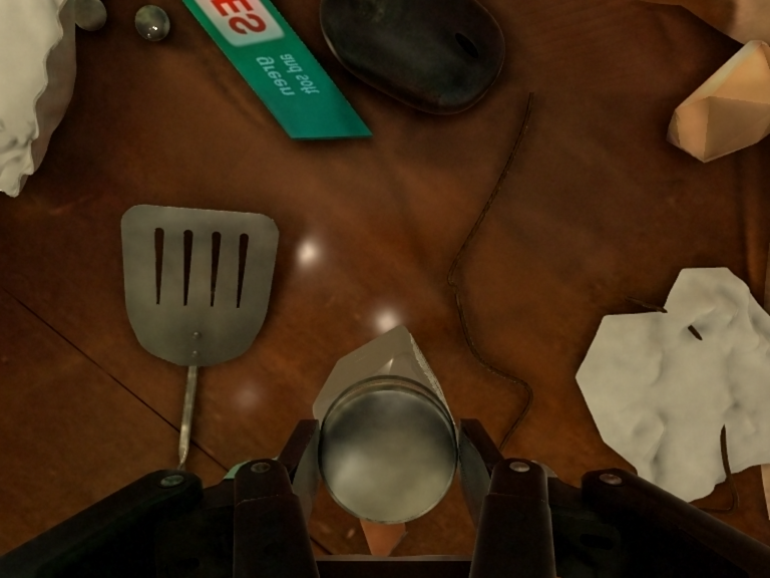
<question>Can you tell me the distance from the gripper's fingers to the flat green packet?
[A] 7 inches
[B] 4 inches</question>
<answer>[A] 7 inches</answer>
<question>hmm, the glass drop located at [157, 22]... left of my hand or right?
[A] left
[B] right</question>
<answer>[A] left</answer>
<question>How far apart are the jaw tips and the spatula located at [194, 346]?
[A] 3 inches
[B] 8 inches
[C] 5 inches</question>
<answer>[C] 5 inches</answer>
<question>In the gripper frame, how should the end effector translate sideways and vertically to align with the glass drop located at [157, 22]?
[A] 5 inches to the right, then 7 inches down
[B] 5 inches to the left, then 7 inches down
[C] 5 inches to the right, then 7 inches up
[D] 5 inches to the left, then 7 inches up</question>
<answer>[D] 5 inches to the left, then 7 inches up</answer>
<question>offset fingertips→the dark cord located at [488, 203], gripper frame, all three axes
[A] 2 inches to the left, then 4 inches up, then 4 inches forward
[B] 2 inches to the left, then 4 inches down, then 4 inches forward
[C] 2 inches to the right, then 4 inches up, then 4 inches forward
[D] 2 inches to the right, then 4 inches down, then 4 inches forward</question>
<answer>[C] 2 inches to the right, then 4 inches up, then 4 inches forward</answer>
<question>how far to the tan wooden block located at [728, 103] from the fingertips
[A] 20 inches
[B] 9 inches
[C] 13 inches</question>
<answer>[B] 9 inches</answer>
